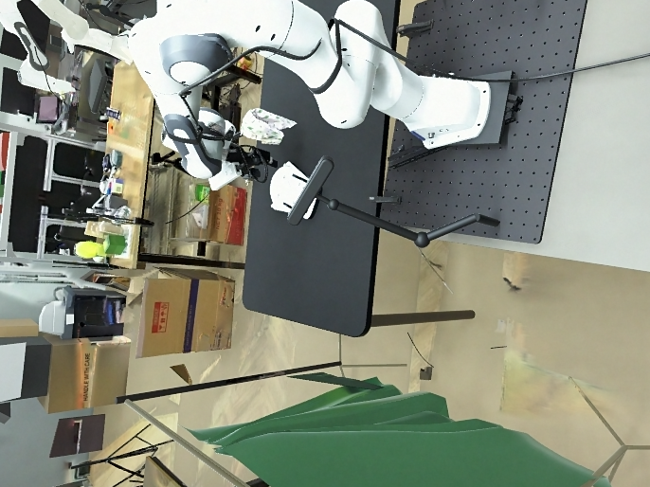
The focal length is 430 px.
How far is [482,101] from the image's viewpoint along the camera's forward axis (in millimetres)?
1040

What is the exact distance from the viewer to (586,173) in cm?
91.5

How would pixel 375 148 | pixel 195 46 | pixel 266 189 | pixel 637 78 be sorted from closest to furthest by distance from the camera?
pixel 195 46
pixel 637 78
pixel 375 148
pixel 266 189

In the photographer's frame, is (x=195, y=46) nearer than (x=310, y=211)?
Yes

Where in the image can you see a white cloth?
[257, 120]

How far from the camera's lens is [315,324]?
1.461m

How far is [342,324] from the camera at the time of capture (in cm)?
136.9

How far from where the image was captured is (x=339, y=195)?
4.703 feet

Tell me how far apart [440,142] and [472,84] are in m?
0.154

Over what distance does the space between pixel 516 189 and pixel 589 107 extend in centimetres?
22.1

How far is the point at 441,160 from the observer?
1162 millimetres

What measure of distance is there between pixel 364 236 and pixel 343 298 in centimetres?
21.5

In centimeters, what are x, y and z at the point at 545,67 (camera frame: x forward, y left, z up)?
(98.7, -50.6, 40.3)

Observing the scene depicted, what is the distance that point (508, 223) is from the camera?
1014 mm

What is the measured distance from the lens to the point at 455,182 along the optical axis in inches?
44.30

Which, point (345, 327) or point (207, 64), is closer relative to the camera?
point (207, 64)

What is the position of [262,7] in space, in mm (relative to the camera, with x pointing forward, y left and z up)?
(712, 102, 387)

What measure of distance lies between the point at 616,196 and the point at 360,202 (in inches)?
27.16
